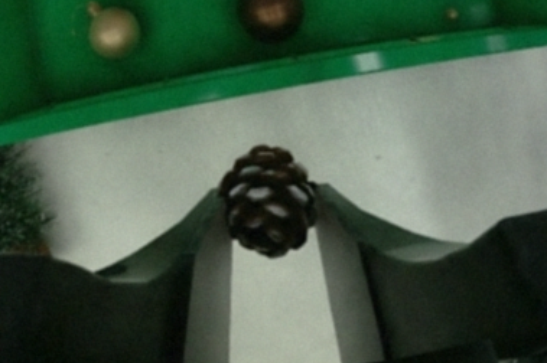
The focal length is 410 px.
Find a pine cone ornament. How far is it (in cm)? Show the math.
Pixel: (283, 221)
Edge pixels: (232, 168), (306, 241)
Apparent size = sqrt((306 - 232)**2 + (241 - 168)**2) = 104 px
Real size ~ 3.4 cm
Distance from the camera = focal length * real size / apparent size = 410 * 3.4 / 104 = 13.4 cm
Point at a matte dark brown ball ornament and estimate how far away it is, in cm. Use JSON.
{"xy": [269, 9], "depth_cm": 20.8}
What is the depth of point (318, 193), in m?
0.128
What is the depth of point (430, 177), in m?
0.279
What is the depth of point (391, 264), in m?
0.065
